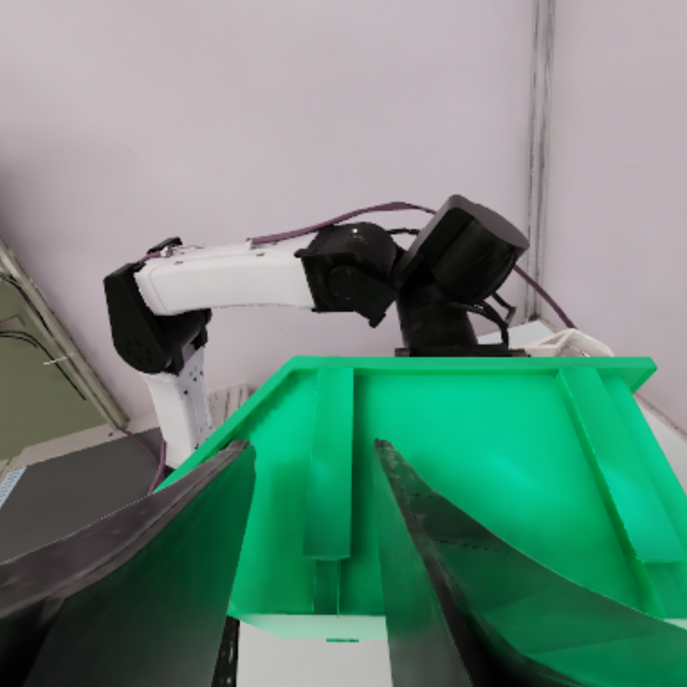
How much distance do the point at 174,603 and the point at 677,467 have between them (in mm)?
748

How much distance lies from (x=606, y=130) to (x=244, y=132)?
0.61m

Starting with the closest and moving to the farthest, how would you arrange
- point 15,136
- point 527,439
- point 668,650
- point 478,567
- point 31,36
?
point 668,650, point 478,567, point 527,439, point 31,36, point 15,136

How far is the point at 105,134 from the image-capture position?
62.9 centimetres

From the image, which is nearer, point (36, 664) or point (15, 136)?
point (36, 664)

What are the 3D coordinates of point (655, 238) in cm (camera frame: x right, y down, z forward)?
(48.4, -17.2, 57.4)

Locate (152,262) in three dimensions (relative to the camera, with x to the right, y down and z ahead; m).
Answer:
(-0.186, -0.087, 0.378)

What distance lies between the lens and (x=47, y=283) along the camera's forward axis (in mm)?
759

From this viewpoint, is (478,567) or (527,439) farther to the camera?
(527,439)

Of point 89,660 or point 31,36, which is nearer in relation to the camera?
point 89,660

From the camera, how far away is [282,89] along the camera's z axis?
62.7 centimetres

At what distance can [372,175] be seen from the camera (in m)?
0.73

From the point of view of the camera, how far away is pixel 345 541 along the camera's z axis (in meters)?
0.12

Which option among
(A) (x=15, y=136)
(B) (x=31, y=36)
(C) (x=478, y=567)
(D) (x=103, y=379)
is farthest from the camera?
(D) (x=103, y=379)

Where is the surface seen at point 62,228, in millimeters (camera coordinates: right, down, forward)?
(-516, -226, 705)

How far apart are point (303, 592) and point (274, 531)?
0.060 feet

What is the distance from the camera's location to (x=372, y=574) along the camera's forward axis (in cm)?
12.2

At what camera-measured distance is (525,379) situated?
0.513ft

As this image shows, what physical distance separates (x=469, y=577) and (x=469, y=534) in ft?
0.05

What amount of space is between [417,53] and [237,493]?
78.1 cm

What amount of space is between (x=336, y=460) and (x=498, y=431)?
61 millimetres

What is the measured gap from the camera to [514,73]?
0.67 meters

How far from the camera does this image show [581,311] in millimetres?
804
